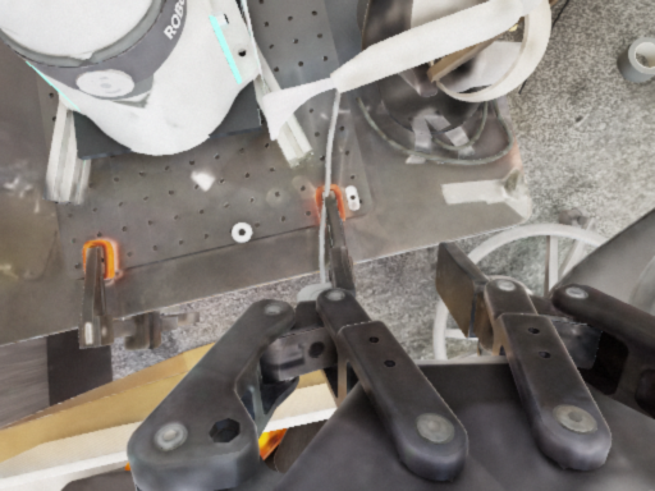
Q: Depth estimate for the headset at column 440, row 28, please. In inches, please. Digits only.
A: 9.6
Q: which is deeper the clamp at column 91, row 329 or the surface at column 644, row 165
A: surface at column 644, row 165
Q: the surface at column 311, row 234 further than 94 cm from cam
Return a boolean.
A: False
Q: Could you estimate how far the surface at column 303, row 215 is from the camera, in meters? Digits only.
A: 0.412
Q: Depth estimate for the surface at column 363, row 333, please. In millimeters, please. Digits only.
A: 101
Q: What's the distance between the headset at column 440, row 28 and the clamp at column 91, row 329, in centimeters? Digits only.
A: 35.9
